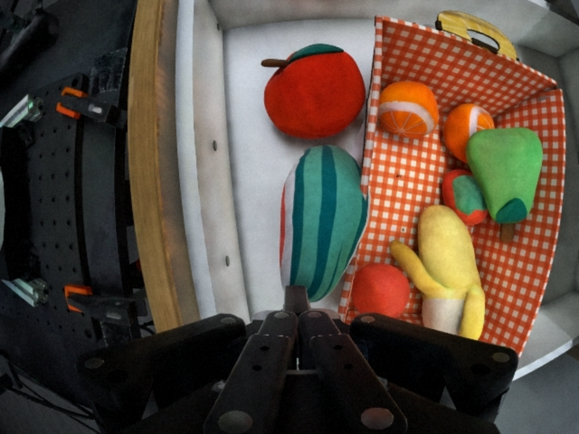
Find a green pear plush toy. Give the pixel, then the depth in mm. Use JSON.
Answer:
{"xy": [511, 158], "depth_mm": 153}

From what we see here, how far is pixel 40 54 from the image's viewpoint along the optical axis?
0.718ft

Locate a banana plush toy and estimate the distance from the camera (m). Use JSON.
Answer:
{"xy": [438, 250], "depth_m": 0.210}

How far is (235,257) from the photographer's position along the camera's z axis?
24.3cm

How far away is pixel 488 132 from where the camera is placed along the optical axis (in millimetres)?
172

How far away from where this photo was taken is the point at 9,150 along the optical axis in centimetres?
18.8

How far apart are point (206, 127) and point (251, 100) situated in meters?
0.082

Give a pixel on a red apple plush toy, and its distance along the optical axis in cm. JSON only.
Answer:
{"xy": [323, 104], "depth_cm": 18.4}

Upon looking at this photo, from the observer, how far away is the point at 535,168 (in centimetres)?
14.7

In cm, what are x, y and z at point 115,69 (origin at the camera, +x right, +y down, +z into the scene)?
(-18.4, -15.6, 22.2)

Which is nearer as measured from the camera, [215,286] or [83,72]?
[215,286]

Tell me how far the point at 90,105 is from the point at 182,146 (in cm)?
11.8

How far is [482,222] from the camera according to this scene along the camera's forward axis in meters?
0.236

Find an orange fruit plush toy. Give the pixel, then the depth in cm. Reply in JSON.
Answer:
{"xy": [410, 100], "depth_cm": 18.6}

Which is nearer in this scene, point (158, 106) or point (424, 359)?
point (424, 359)

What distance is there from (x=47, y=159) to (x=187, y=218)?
221 mm

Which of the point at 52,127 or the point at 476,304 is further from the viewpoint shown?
the point at 52,127

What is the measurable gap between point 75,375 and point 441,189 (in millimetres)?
512

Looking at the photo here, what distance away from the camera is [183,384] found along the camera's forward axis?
71 millimetres

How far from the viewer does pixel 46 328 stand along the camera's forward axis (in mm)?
238

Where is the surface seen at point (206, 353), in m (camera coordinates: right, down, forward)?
(-0.029, 0.048, 0.087)
